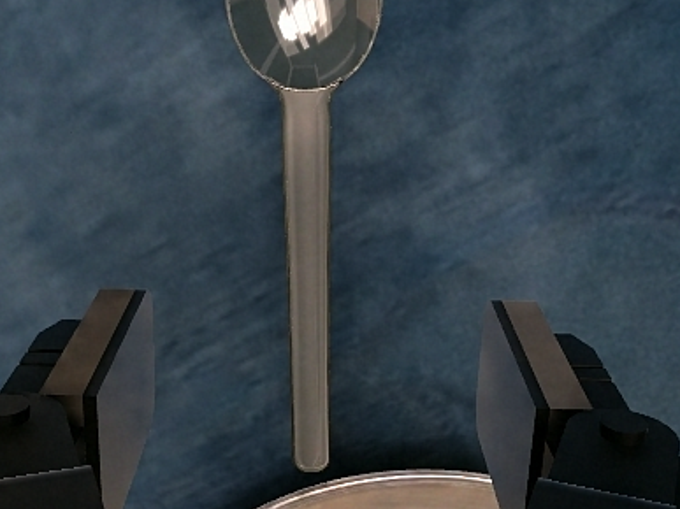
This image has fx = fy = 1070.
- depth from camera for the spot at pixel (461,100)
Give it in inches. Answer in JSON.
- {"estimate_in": 8.6}
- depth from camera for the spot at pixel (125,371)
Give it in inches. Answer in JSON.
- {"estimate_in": 5.4}
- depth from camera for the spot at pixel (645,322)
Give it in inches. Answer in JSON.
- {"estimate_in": 9.3}
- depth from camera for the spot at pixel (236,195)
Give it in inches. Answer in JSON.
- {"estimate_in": 8.8}
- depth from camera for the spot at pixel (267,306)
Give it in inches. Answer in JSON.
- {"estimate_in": 9.2}
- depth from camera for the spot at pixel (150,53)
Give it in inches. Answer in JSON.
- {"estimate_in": 8.4}
